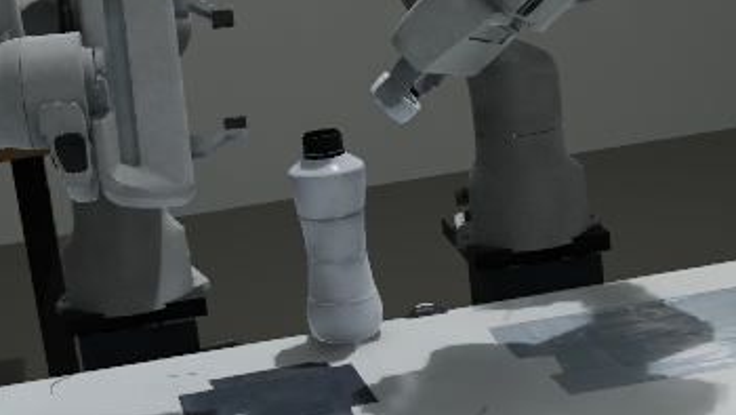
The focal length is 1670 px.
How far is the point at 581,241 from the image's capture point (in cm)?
204.4

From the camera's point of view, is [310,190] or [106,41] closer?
[106,41]

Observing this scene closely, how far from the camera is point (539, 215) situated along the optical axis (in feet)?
6.648

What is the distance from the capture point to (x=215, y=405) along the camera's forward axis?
4.330 ft

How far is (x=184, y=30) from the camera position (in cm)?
190.2

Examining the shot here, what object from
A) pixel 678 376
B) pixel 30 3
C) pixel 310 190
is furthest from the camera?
pixel 30 3

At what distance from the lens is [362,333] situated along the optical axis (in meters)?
1.433

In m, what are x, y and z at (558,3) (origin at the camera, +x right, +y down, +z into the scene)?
(0.144, -0.155, 1.273)

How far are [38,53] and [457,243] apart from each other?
0.892 m

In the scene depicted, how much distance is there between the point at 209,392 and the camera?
135.1 centimetres

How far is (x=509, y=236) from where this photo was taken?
2033 millimetres

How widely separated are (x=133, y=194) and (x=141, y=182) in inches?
0.47

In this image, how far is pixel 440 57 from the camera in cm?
122.3

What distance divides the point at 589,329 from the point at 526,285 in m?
0.642

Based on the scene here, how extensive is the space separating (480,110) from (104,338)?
0.528 m

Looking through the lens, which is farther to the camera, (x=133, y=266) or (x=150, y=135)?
(x=133, y=266)

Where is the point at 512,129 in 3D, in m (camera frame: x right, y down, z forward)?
(0.173, -0.093, 2.009)
